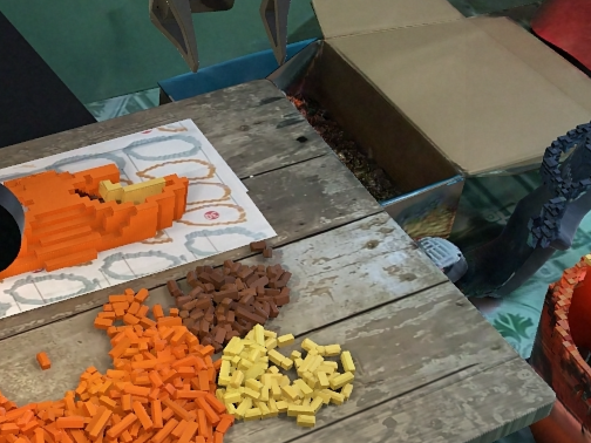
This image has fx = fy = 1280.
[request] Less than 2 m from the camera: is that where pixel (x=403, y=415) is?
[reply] yes
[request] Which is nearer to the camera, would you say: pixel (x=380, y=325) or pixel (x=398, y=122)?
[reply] pixel (x=380, y=325)
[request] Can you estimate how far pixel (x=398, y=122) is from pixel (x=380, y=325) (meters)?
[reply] 0.66 m
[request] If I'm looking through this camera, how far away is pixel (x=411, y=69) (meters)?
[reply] 1.85 m
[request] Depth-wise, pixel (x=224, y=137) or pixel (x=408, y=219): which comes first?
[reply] pixel (x=224, y=137)
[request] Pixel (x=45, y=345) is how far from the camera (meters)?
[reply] 1.07 m
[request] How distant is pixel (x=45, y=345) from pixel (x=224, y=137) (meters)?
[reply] 0.34 m
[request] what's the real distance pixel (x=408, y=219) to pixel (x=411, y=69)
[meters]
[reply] 0.30 m
